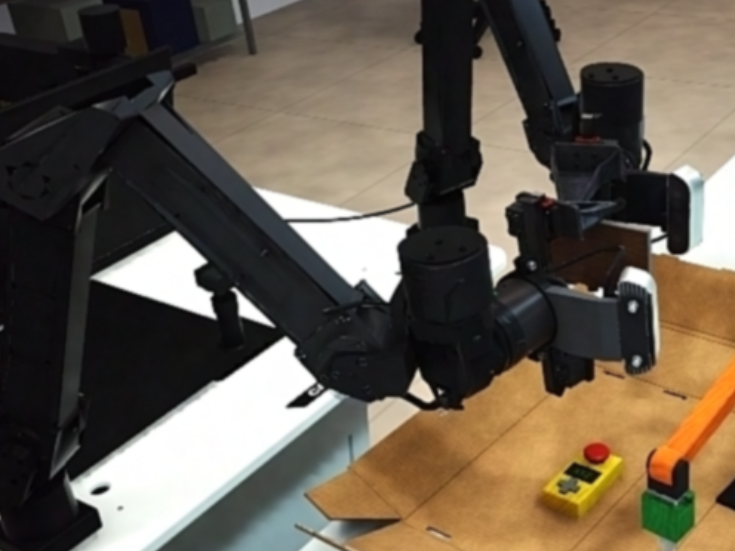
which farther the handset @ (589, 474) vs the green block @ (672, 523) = handset
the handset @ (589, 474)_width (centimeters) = 4.1
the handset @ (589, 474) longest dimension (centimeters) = 6.9
